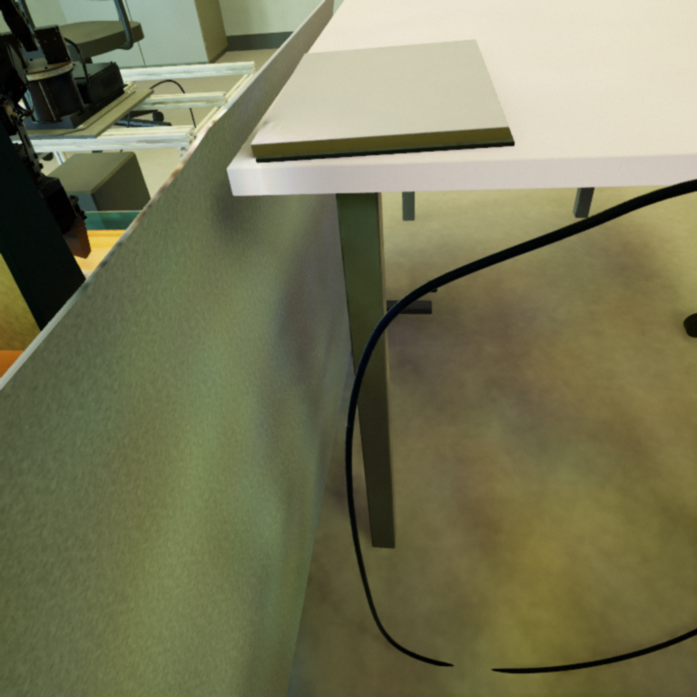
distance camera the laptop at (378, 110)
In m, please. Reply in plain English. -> 0.483 m.
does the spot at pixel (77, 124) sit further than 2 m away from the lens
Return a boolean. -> False
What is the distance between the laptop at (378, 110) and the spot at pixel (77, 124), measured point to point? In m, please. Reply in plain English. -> I'd say 0.622 m.
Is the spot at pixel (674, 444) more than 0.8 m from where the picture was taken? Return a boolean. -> True
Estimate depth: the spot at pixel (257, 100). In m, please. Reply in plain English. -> 0.611 m or so.
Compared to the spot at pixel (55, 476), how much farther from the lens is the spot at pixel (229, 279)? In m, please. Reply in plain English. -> Roughly 0.287 m.
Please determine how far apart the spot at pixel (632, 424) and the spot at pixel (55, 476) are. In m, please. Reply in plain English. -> About 1.079 m.
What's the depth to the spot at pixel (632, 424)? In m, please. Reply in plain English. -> Roughly 1.087 m.
